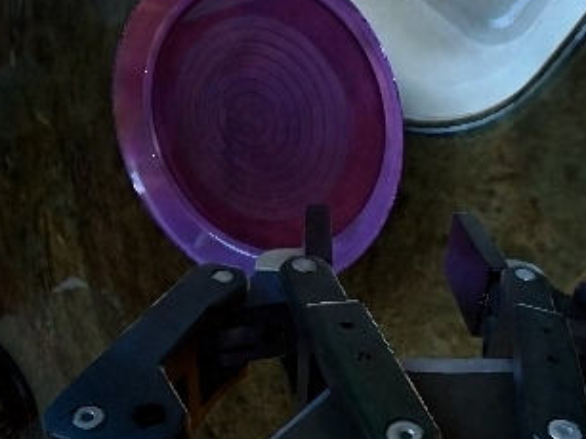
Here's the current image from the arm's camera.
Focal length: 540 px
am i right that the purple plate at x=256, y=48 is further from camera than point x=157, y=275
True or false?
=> False
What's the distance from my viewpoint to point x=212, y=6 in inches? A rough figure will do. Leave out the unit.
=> 11
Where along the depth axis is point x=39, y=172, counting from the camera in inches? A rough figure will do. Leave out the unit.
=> 17
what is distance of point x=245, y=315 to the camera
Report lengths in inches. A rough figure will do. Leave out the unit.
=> 5
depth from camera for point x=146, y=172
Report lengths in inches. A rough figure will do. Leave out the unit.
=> 13
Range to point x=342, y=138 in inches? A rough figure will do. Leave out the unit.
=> 11
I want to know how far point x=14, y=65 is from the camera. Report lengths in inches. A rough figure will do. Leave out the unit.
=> 16
